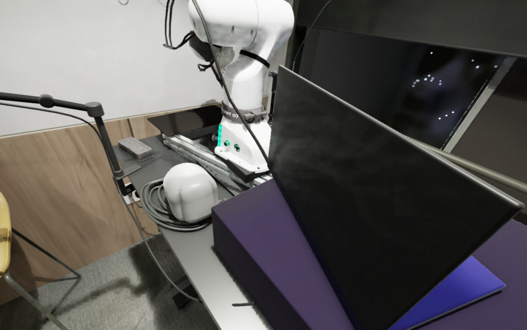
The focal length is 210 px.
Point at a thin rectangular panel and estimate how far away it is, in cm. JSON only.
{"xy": [185, 120], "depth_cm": 82.7}
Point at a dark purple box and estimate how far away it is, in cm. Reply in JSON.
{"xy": [260, 244], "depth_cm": 33.3}
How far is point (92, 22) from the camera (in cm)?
81.3
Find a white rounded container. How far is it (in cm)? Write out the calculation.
Location: (199, 191)
Edge pixels: (167, 199), (216, 183)
Size in the image = √((216 − 167)² + (199 − 183)²) = 52 px
Real size ≈ 10.6 cm
Depth = focal length × real size / size in the image = 210 × 10.6 / 52 = 42.8 cm
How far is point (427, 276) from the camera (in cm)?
16.0
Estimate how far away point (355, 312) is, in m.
0.25
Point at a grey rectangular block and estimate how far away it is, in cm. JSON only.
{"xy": [144, 152], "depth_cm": 67.9}
